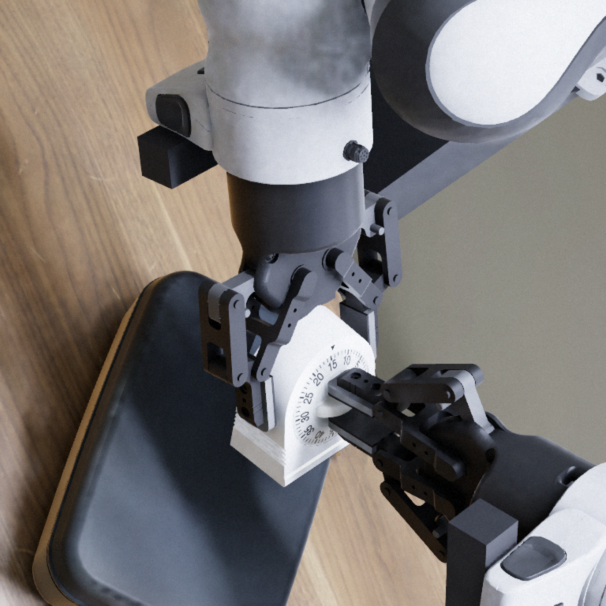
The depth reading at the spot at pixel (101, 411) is 1.20 m.
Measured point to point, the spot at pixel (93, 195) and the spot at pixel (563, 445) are 1.36 m apart.
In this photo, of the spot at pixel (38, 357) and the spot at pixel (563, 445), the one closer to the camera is the spot at pixel (38, 357).
